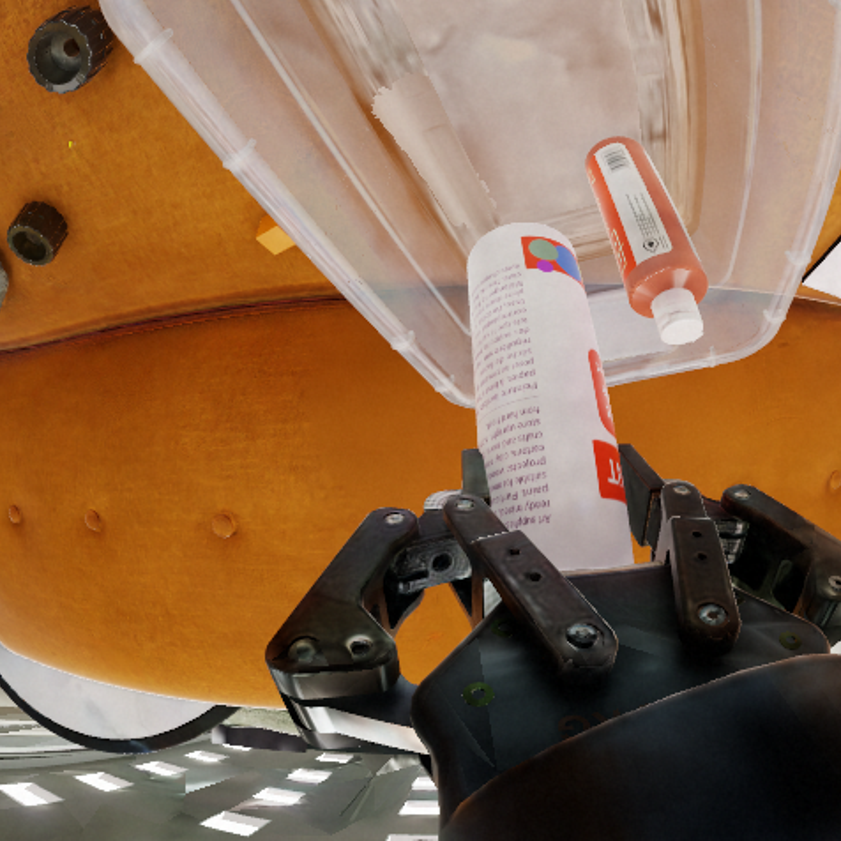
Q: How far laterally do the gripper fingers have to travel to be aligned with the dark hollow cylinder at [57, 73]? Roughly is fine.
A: 30 cm left
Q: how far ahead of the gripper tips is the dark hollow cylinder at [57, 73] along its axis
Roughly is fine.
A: 8 cm
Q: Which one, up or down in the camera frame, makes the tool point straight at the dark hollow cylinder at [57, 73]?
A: up
